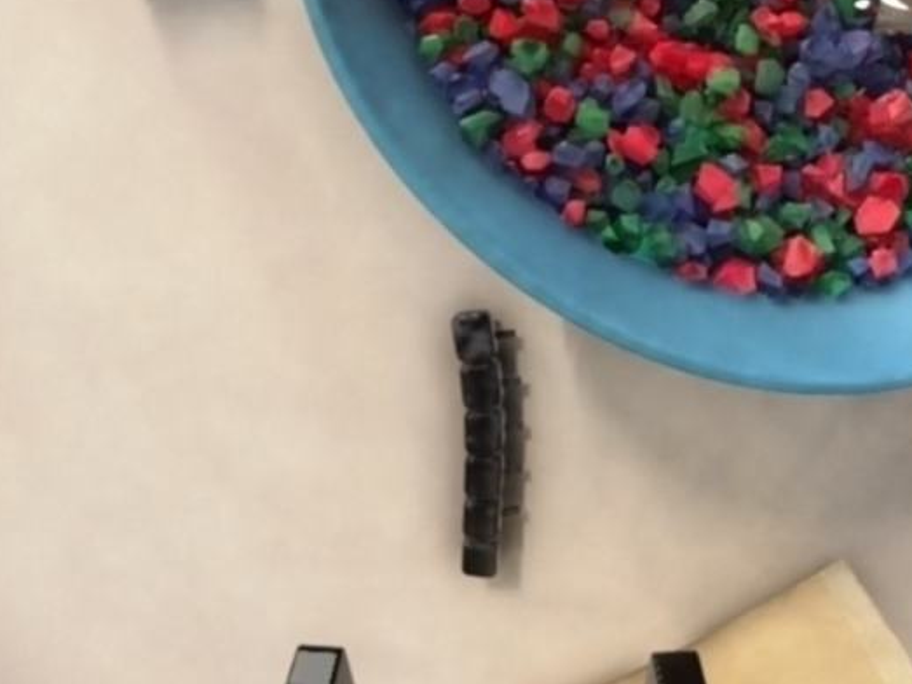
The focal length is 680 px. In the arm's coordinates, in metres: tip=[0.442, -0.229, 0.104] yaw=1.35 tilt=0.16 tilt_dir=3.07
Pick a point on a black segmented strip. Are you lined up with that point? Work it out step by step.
Black segmented strip: at (489, 398)
Spot straight below the gripper: (514, 455)
Gap right in the image ~ -0.006 m
Gap up in the image ~ 0.019 m
Image right, in the arm's axes = (cos(yaw), sin(yaw)) = (cos(1.35), sin(1.35)) = (0.219, 0.976)
Image up, in the arm's axes = (-sin(yaw), cos(yaw)) = (-0.976, 0.219)
Move = gap right * image right + gap up * image up = -0.006 * (0.219, 0.976) + 0.019 * (-0.976, 0.219) = (-0.020, -0.002) m
New position = tip + move = (0.442, -0.229) + (-0.020, -0.002) = (0.422, -0.231) m
Length of the move = sqrt((-0.020)**2 + (-0.002)**2) = 0.02010 m
Lined up (within 0.02 m)? 0.02010 >= 0.02, so no
